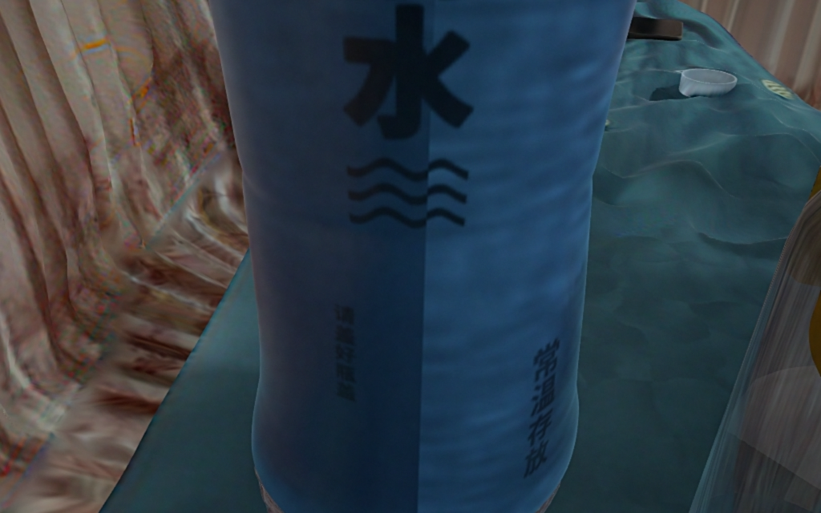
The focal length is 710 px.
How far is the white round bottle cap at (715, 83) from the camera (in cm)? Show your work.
True size ≈ 3.9 cm
Endpoints: (680, 82), (735, 84)
Size in the image = √((735 - 680)² + (84 - 82)²) = 55 px
Depth = focal length · true size / size in the image = 710 · 3.9 / 55 = 50.3 cm
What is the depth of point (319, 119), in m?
0.114
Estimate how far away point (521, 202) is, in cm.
12.4
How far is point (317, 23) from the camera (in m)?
0.105
